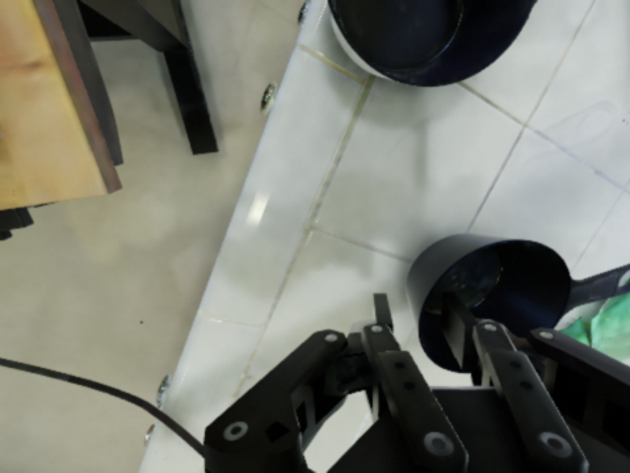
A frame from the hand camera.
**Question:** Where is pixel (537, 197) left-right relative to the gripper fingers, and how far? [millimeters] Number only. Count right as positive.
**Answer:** 97

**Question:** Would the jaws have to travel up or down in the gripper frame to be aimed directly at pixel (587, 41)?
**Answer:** up

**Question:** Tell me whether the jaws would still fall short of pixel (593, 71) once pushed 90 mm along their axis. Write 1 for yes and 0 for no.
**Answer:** 0

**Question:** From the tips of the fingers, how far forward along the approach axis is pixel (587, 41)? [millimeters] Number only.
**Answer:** 56

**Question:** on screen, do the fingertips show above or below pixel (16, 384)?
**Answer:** above

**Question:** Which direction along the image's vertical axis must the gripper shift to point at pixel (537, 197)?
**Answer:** up

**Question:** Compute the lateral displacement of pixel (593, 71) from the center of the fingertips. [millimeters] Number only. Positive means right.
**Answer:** 120

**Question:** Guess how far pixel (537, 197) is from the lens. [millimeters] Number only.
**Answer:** 220

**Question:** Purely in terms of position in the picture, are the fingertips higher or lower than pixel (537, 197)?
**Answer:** lower

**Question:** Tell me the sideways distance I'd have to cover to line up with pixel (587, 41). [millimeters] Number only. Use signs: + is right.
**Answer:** 110

